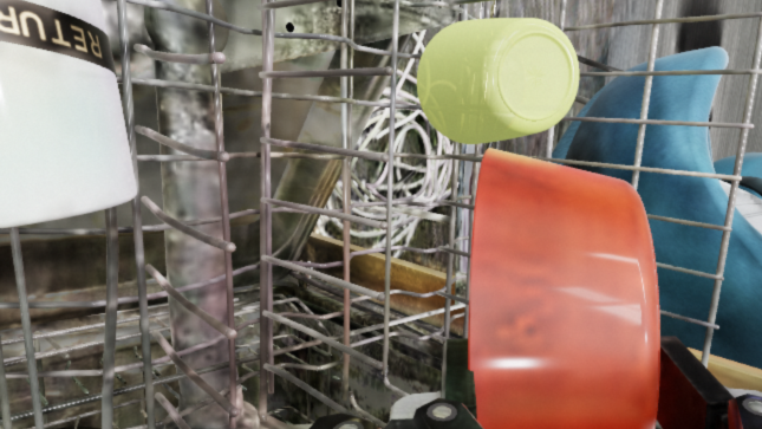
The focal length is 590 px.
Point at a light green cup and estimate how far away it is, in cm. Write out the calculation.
Position in the image: (482, 75)
Endpoints: (497, 17), (497, 140)
Size in the image = 140 - 17 = 123 px
Physical size: about 6.5 cm
Distance = focal length * physical size / size in the image = 590 * 6.5 / 123 = 31.2 cm
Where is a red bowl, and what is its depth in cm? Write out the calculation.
Position in the image: (548, 379)
Endpoints: (467, 325), (660, 325)
Size in the image = 660 - 467 = 193 px
Physical size: about 4.9 cm
Distance = focal length * physical size / size in the image = 590 * 4.9 / 193 = 15.0 cm
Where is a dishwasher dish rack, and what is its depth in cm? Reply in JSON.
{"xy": [238, 17], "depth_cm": 31.0}
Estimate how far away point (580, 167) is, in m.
0.87
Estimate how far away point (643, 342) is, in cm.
14.6
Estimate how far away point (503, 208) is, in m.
0.15
